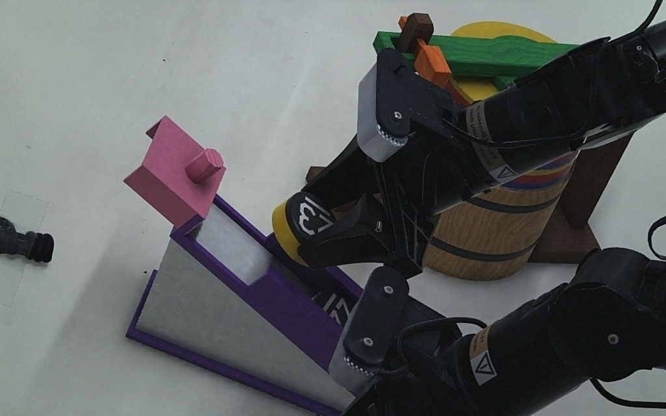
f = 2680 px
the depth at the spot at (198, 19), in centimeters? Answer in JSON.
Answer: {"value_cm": 222}
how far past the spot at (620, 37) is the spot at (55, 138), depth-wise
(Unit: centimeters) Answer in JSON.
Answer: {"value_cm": 32}
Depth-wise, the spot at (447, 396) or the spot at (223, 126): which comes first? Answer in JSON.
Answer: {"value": "spot at (447, 396)"}
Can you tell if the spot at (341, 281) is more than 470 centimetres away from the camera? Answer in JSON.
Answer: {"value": false}
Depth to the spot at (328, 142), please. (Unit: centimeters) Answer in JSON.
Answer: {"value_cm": 216}
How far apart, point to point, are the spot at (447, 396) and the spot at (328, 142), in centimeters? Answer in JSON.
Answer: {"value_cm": 64}
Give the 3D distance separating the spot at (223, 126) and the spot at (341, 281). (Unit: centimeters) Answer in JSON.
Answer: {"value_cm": 26}
